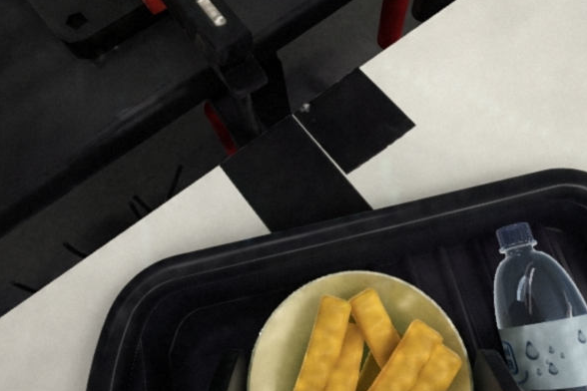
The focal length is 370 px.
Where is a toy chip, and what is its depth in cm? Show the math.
Pixel: (335, 314)
Endpoints: (303, 361), (331, 370)
Apparent size = sqrt((331 - 303)^2 + (370 - 361)^2) = 29 px
Physical size: about 1.1 cm
Depth = focal length * physical size / apparent size = 370 * 1.1 / 29 = 14.0 cm
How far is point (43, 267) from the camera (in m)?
0.981
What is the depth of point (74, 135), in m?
0.184
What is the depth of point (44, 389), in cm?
17.0
